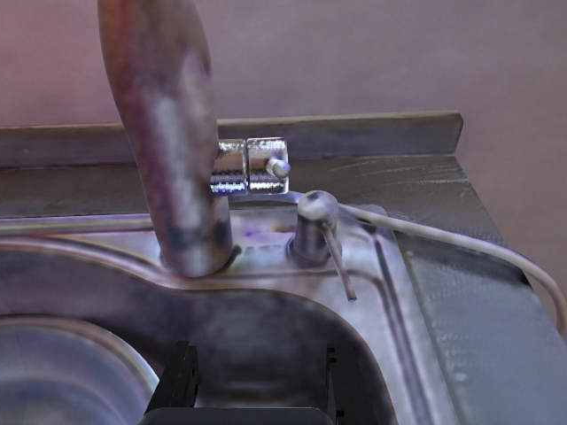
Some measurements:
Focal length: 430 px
Is the distance from the camera to pixel [305, 284] smaller than the distance from the camera to the metal tap seen at [178, 62]? Return a boolean. Answer: false
How far away does the thin whitish tube seen at [548, 285] sit from the point where this was shot? Answer: about 323 mm
Work out how far the small domed metal cylinder seen at [311, 212] is from the camera's viewpoint. Answer: about 303 mm
What's the depth to pixel [342, 308]? Answer: about 310 mm
What's farther from the viewpoint: the shiny metal cylinder seen at [274, 154] or pixel [165, 253]? Answer: pixel [165, 253]
Say which is more distant from the camera: pixel [28, 326] or pixel [190, 367]. Answer: pixel [28, 326]
Of pixel [164, 382] and pixel [320, 317], which sits deeper in the scene? Answer: pixel [320, 317]
how far is the metal tap seen at [178, 62] from the small domed metal cylinder seen at [311, 212] in real life Answer: about 136 mm
